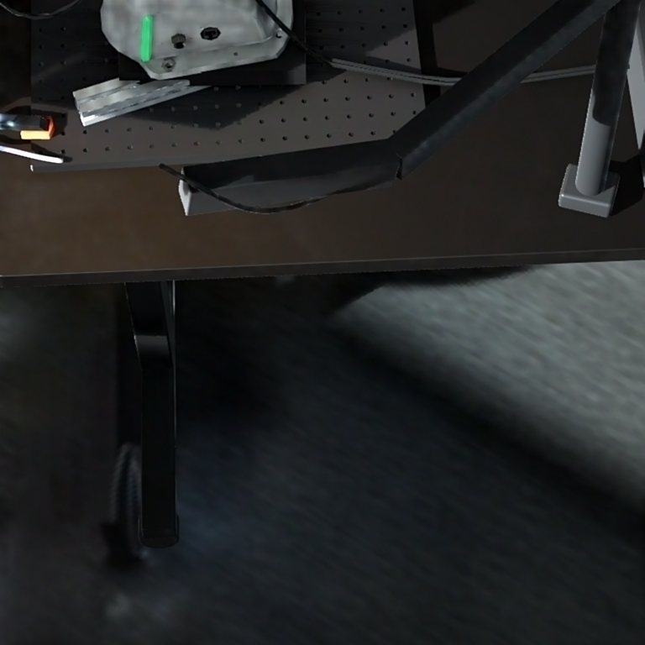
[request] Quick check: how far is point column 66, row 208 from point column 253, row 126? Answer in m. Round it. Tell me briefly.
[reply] Best guess: 0.2m.
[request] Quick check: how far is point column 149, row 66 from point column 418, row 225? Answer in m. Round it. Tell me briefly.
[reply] Best guess: 0.4m.
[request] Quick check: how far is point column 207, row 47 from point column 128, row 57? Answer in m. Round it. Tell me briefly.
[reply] Best guess: 0.1m.
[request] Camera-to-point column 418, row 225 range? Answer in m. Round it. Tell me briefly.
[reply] About 2.2m.
